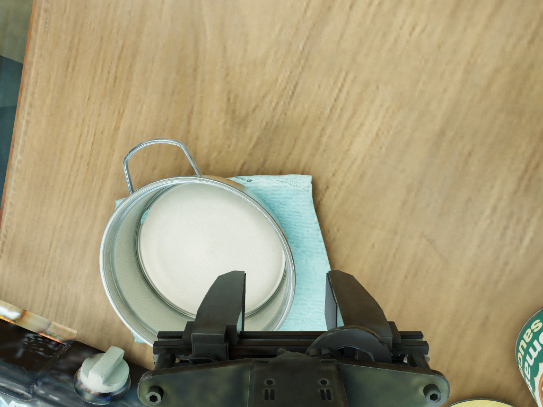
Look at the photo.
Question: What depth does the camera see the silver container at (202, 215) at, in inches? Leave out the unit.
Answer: 10.2

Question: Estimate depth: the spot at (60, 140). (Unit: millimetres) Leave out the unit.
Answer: 269

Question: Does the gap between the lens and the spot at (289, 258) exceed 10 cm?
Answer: Yep

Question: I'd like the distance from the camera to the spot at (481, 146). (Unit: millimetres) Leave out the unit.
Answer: 233

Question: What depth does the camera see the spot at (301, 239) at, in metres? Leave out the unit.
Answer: 0.253

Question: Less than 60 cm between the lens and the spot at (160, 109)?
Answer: Yep

